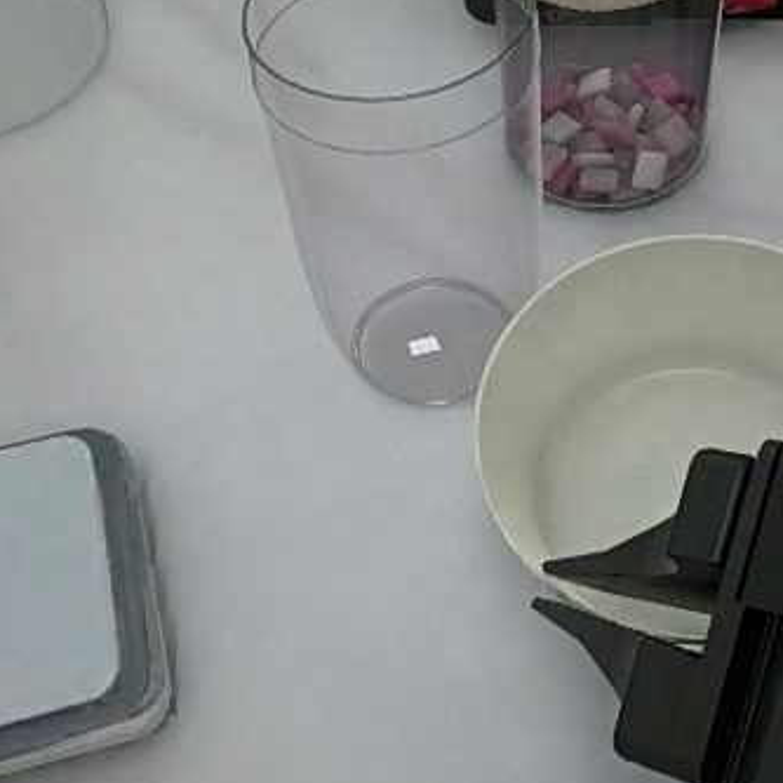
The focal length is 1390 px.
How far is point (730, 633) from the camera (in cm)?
23.2
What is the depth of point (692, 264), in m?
0.40
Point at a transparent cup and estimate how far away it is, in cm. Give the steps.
Position in the image: (422, 186)
Opposite edges: (275, 164), (540, 160)
Apparent span = sqrt((540 - 275)^2 + (164 - 160)^2) = 265 px
Real span: about 8.0 cm
Depth = focal length * real span / apparent span = 1390 * 8.0 / 265 = 42.0 cm
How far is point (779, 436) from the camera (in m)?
0.41
